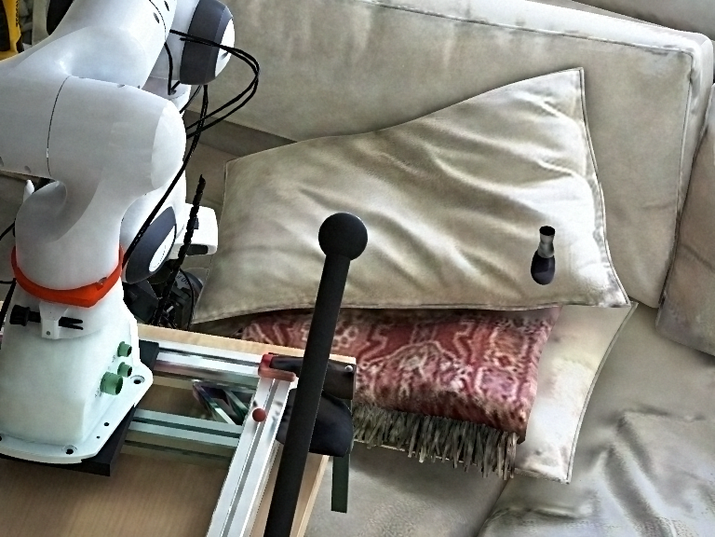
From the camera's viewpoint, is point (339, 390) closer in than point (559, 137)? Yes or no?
yes

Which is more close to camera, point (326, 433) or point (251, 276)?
point (326, 433)

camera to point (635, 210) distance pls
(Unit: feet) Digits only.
11.8

